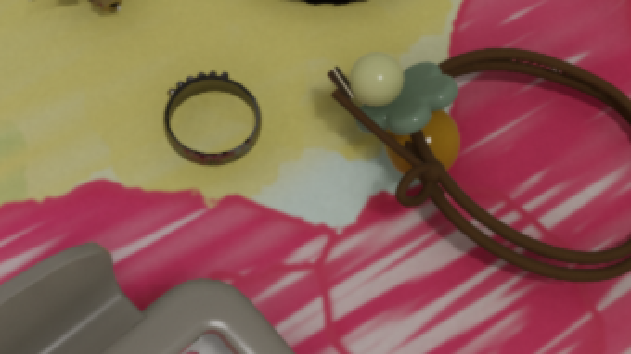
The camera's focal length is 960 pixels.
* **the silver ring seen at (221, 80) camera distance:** 0.214 m.
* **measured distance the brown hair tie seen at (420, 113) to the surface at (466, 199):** 0.019 m.
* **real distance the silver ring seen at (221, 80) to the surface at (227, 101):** 0.006 m.
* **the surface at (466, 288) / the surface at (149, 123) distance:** 0.078 m.
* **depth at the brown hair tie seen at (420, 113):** 0.192 m.
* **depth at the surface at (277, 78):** 0.221 m.
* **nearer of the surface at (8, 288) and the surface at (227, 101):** The surface at (8, 288).
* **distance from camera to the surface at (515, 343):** 0.193 m.
